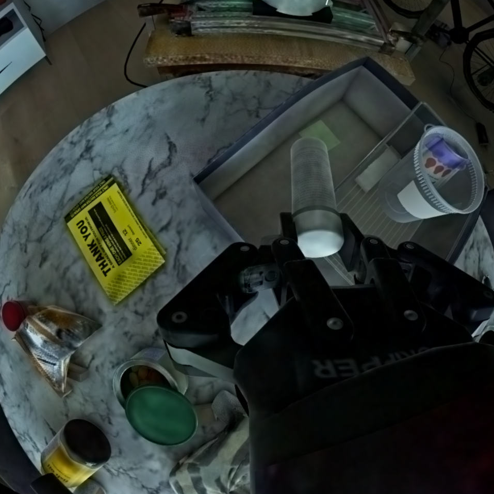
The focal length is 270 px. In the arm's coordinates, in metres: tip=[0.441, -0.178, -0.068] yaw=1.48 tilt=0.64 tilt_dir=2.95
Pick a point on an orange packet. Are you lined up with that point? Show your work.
Orange packet: pixel (62, 326)
Going straight down, the gripper lands at: (308, 228)
Error right in the image ≈ -0.274 m
Error up in the image ≈ -0.110 m
Image right, in the arm's axes = (cos(yaw), sin(yaw)) = (cos(1.48), sin(1.48)) = (0.091, 0.996)
Image up, in the arm's axes = (-sin(yaw), cos(yaw)) = (-0.996, 0.091)
Move = error right * image right + error up * image up = -0.274 * (0.091, 0.996) + (-0.110) * (-0.996, 0.091) = (0.085, -0.283) m
Goal = tip + move = (0.441, -0.178) + (0.085, -0.283) = (0.526, -0.461) m
Length of the move = sqrt(0.085^2 + (-0.283)^2) = 0.295 m
Lined up (within 0.02 m)? 0.295 >= 0.02, so no
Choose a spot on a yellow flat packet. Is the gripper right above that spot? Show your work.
Yellow flat packet: pixel (92, 228)
Going straight down, the gripper lands at: (308, 228)
Error right in the image ≈ -0.263 m
Error up in the image ≈ 0.025 m
Image right, in the arm's axes = (cos(yaw), sin(yaw)) = (cos(1.48), sin(1.48)) = (0.091, 0.996)
Image up, in the arm's axes = (-sin(yaw), cos(yaw)) = (-0.996, 0.091)
Move = error right * image right + error up * image up = -0.263 * (0.091, 0.996) + 0.025 * (-0.996, 0.091) = (-0.049, -0.260) m
Goal = tip + move = (0.441, -0.178) + (-0.049, -0.260) = (0.392, -0.438) m
Length of the move = sqrt((-0.049)^2 + (-0.260)^2) = 0.265 m
Lined up (within 0.02 m)? 0.265 >= 0.02, so no
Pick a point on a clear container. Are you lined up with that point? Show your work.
Clear container: pixel (396, 193)
Going straight down, the gripper lands at: (308, 228)
Error right in the image ≈ 0.161 m
Error up in the image ≈ 0.075 m
Image right, in the arm's axes = (cos(yaw), sin(yaw)) = (cos(1.48), sin(1.48)) = (0.091, 0.996)
Image up, in the arm's axes = (-sin(yaw), cos(yaw)) = (-0.996, 0.091)
Move = error right * image right + error up * image up = 0.161 * (0.091, 0.996) + 0.075 * (-0.996, 0.091) = (-0.060, 0.167) m
Goal = tip + move = (0.441, -0.178) + (-0.060, 0.167) = (0.381, -0.011) m
Length of the move = sqrt((-0.060)^2 + 0.167^2) = 0.177 m
Lined up (within 0.02 m)? 0.177 >= 0.02, so no
